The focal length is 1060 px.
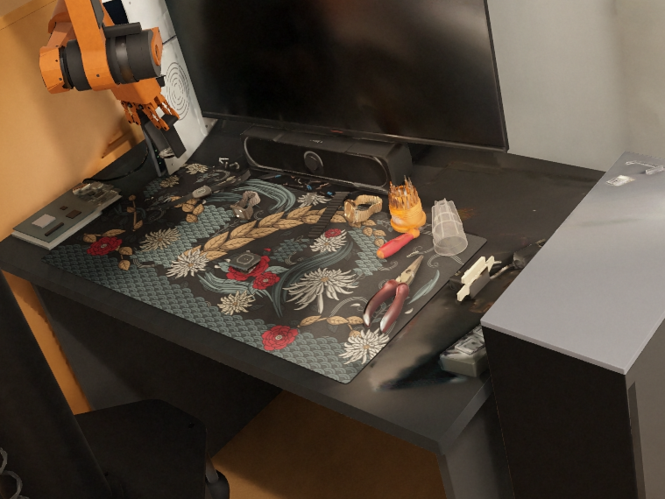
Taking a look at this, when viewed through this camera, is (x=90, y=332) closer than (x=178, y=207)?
No

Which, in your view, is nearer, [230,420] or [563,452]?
[563,452]

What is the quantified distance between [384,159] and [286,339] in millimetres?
377

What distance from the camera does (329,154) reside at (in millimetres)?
1783

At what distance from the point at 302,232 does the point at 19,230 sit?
1.844 feet

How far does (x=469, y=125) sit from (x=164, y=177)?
0.639 meters

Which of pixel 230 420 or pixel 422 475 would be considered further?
pixel 230 420

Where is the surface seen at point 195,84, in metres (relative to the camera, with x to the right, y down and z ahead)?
(-0.249, -0.301, 1.927)

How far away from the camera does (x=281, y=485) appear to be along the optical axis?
229.8 cm

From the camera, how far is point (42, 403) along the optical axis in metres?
1.607

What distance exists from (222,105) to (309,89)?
22.1 centimetres

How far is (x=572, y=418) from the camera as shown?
1202 millimetres

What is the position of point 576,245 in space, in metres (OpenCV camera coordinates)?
(0.298, -0.005, 1.290)

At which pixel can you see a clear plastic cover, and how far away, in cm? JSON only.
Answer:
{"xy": [455, 243], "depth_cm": 155.6}

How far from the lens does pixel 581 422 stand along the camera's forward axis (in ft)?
3.920

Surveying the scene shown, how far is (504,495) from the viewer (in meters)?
1.506

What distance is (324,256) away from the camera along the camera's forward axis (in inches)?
64.63

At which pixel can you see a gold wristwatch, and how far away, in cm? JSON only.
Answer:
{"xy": [352, 214], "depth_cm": 168.1}

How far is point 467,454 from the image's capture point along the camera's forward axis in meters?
1.401

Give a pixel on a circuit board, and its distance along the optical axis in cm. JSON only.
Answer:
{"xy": [68, 203], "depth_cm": 196.7}
